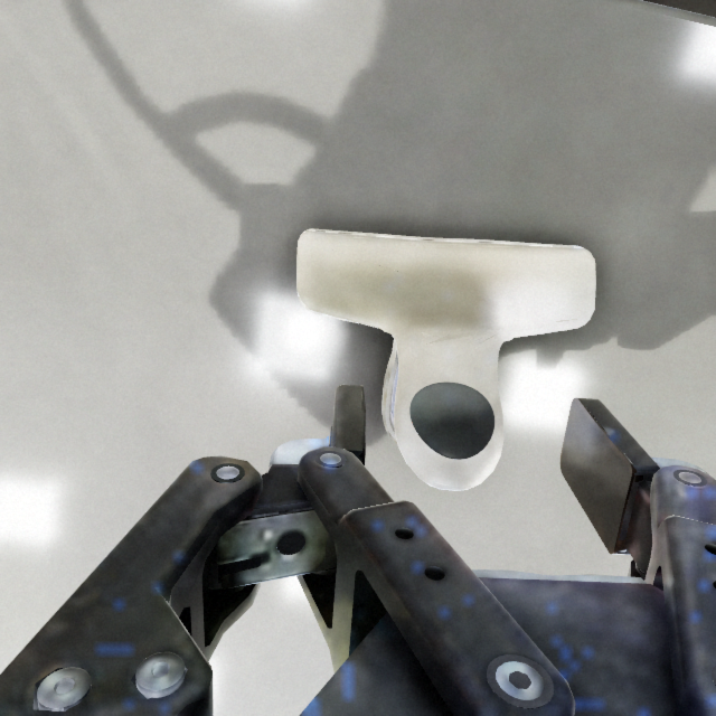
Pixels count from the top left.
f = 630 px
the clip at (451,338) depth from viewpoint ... 7.1 in
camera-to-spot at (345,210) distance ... 7.6 in
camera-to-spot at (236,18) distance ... 6.9 in
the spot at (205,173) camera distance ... 7.4 in
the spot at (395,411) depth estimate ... 6.9 in
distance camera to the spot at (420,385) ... 6.8 in
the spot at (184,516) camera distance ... 3.9 in
